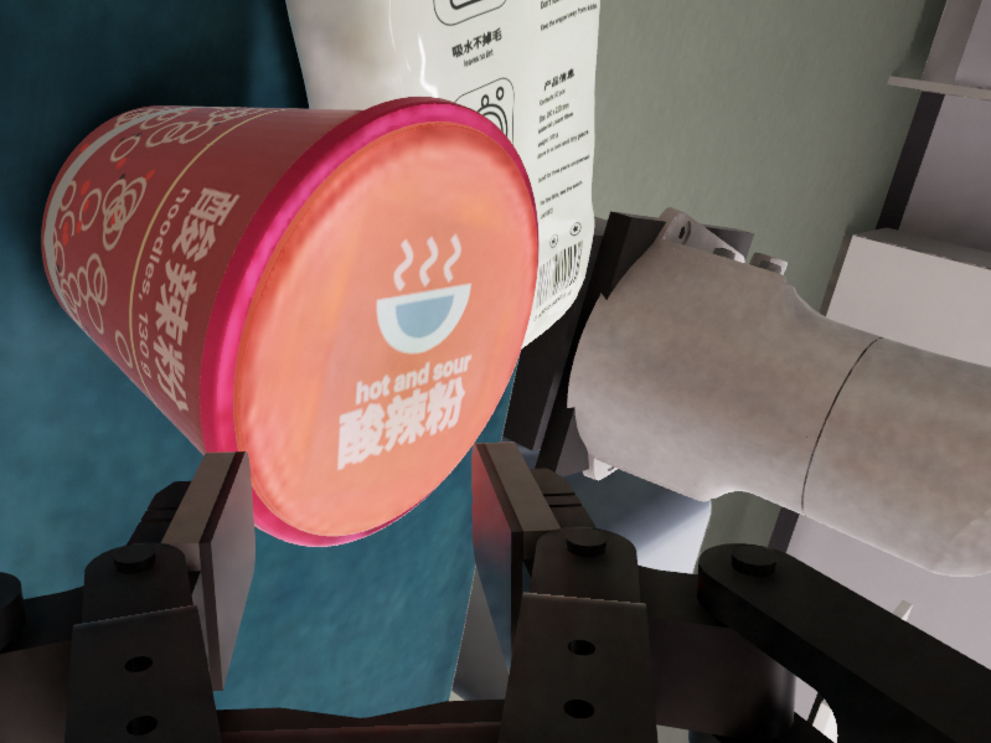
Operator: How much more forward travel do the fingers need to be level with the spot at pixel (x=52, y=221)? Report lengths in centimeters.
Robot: 13.6 centimeters
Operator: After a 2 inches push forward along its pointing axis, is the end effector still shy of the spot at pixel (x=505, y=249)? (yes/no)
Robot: Yes
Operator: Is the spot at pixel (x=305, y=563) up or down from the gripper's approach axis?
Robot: Down
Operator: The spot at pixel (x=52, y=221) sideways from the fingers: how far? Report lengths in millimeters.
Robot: Left by 92 millimeters
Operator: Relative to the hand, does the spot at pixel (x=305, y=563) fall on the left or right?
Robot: Left
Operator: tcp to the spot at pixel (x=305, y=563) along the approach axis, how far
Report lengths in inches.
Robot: 10.4 inches
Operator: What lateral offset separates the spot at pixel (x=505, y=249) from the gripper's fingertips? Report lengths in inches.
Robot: Right by 1.6 inches
